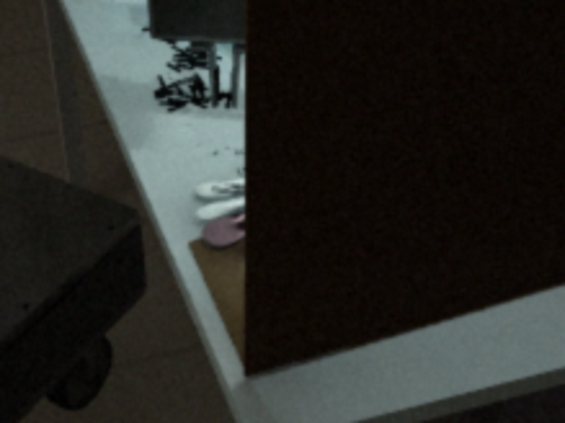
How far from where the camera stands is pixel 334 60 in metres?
0.785

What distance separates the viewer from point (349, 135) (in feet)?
2.734

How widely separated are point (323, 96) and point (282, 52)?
5.6 cm

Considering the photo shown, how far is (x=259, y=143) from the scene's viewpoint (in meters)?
0.800

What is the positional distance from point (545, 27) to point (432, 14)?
10.9 centimetres

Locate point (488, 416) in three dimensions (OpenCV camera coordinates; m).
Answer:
(0.330, 0.330, 1.741)

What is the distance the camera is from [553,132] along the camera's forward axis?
92.7 centimetres

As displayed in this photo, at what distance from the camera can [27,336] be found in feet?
4.870

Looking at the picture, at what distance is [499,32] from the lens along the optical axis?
0.835m

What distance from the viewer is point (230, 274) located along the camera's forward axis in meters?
1.055

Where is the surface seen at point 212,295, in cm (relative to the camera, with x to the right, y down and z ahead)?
(-6.8, 8.2, 103.2)

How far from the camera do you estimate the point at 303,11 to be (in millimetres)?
748

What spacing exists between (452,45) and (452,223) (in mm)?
182

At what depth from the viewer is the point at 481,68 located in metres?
0.849

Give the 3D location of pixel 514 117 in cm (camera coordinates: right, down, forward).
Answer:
(18.9, -7.7, 89.7)

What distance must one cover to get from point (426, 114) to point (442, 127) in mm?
23
